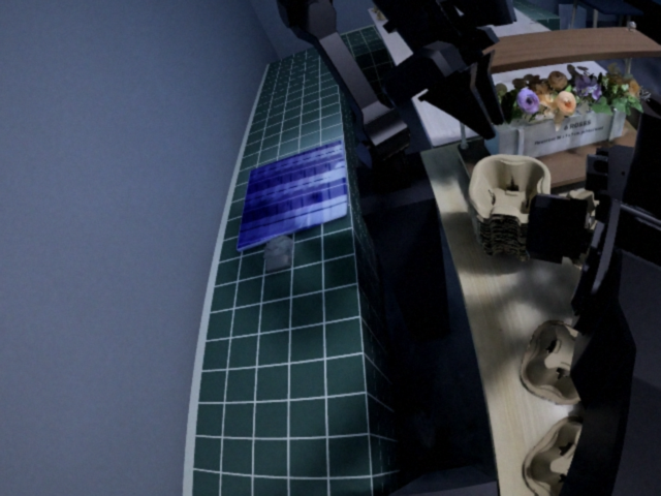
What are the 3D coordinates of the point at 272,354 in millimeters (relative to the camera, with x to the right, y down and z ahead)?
(-160, 292, 886)

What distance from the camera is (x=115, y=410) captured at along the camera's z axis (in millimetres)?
625

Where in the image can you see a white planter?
[532,109]

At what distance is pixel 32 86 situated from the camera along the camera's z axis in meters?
0.53

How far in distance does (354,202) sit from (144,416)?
95.7cm

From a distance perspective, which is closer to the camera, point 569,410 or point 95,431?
point 569,410

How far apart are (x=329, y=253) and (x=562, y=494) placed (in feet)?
3.13

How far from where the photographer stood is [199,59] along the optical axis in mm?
1345

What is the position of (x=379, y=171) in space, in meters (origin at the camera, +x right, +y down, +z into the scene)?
(0.089, -0.140, 0.601)

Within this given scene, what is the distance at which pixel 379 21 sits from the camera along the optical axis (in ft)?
4.04

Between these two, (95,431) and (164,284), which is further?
(164,284)

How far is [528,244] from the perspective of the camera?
0.28 meters

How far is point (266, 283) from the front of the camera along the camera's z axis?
103.8 centimetres

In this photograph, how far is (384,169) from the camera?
593mm

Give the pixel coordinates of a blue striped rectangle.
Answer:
[284, 197]

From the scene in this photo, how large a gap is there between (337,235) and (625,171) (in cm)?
88.5

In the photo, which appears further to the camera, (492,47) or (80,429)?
(80,429)

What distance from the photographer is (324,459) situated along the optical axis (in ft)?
2.22

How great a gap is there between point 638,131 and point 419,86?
6.18 inches

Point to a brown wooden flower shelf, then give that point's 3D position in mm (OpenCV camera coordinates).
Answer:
[546, 49], at (313, -288, 361)
